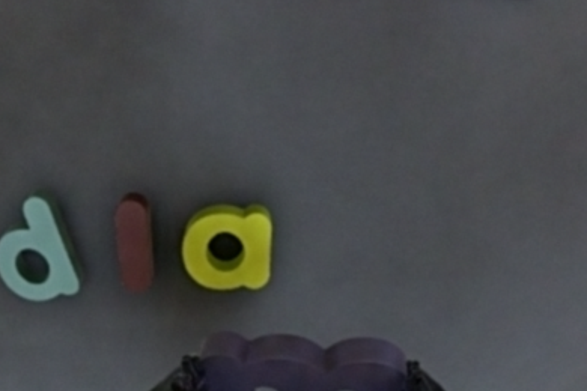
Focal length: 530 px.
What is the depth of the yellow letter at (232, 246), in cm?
14.8
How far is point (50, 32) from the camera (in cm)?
12.2
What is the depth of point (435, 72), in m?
0.142
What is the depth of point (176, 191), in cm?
14.5
